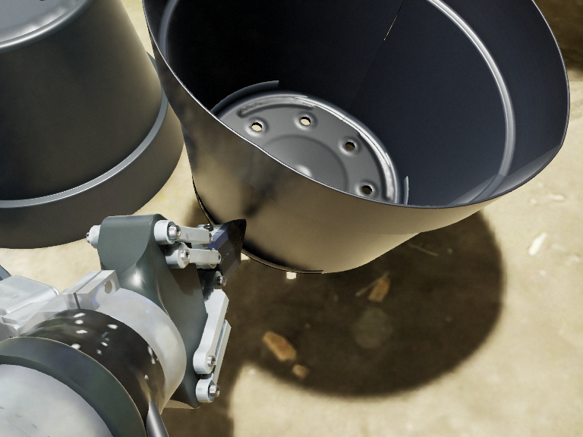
**Question:** I want to know how far point (295, 209) is from the camera.
**Answer:** 31.5 cm.

**Question:** Guess how far point (460, 132) is from the lens.
**Answer:** 42.0 cm.

**Question:** Give the depth of point (24, 337) relative to the camera.
**Answer:** 20.4 cm.

**Question:** how far away is point (419, 245) from the camera in this shot
**Answer:** 48.9 cm.

**Question:** Quick one: depth of point (408, 155)?
**Answer:** 47.1 cm.

**Question:** From where this photo was taken, how far away is point (288, 128)?
**Answer:** 48.4 cm.

**Question:** How far does point (227, 202) lie from the point of view of this shot?
**Answer:** 37.9 cm.

